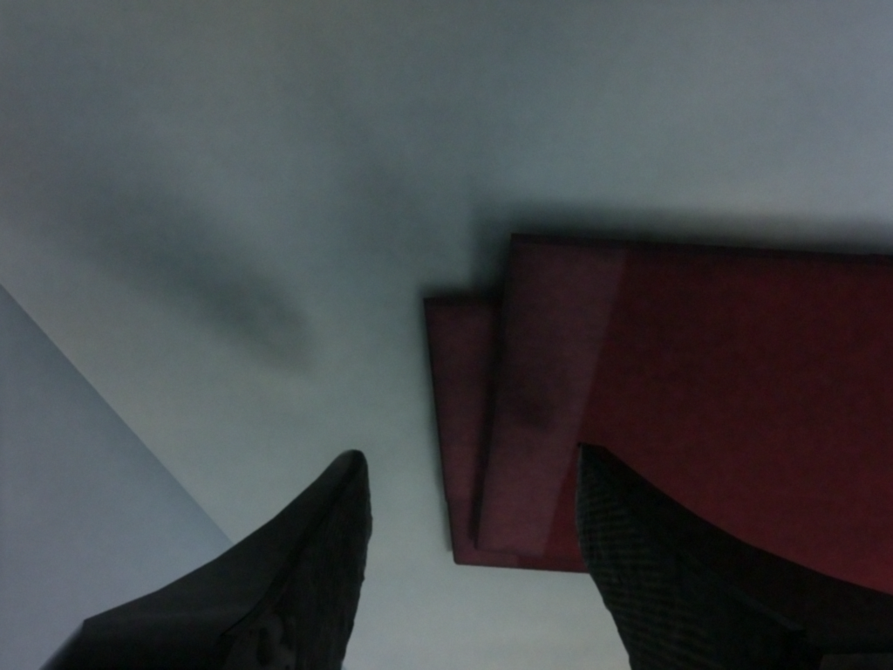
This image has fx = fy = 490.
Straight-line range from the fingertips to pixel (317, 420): 5.6 cm.
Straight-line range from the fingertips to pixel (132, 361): 10.4 cm.
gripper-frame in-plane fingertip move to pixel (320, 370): Left: 4.4 cm and up: 1.8 cm.
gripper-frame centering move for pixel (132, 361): Left: 9.9 cm and up: 1.9 cm.
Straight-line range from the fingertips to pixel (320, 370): 5.2 cm.
